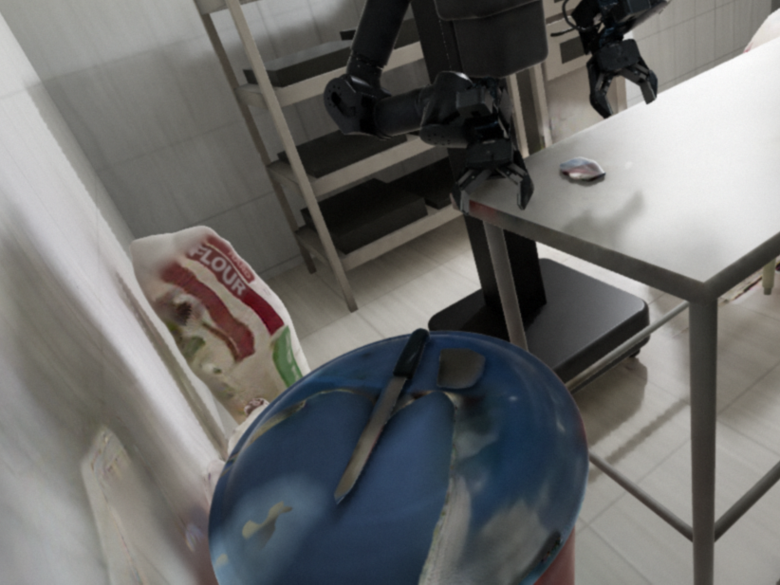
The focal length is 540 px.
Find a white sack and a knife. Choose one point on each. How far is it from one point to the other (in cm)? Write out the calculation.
White sack: pixel (174, 267), depth ~ 150.2 cm
Knife: pixel (407, 362), depth ~ 90.4 cm
Difference in the image plane ~ 71.6 cm
Depth difference = 150.2 - 90.4 = 59.8 cm
Total distance = sqrt(difference in the image plane**2 + depth difference**2) = sqrt(71.6**2 + 59.8**2) = 93.3 cm
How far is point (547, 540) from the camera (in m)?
0.648
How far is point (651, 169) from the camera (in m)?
1.000
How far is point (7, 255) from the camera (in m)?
0.708
